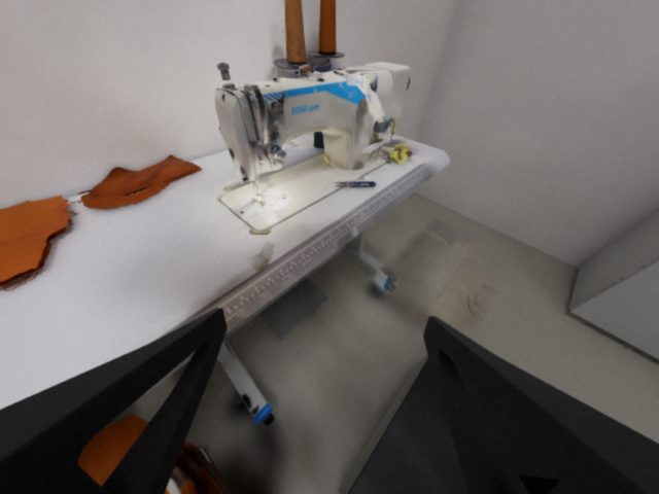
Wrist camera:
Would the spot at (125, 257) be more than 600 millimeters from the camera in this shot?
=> No.
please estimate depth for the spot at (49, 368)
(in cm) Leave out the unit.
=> 26.5
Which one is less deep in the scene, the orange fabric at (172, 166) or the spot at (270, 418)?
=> orange fabric at (172, 166)
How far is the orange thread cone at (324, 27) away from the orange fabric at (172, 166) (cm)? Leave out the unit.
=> 59.8
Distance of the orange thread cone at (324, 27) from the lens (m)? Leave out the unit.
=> 0.645
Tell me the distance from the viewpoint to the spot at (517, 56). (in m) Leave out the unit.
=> 1.101
